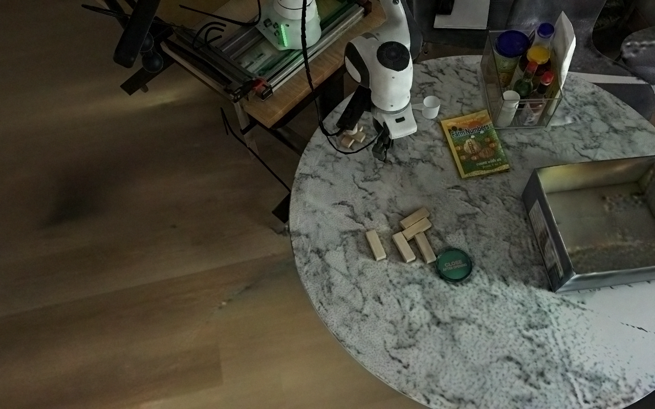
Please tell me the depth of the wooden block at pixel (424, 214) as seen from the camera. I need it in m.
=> 1.29
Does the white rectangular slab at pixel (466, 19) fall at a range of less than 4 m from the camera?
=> yes
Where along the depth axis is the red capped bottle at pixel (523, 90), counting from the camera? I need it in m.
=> 1.34
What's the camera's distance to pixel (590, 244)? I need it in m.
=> 1.24
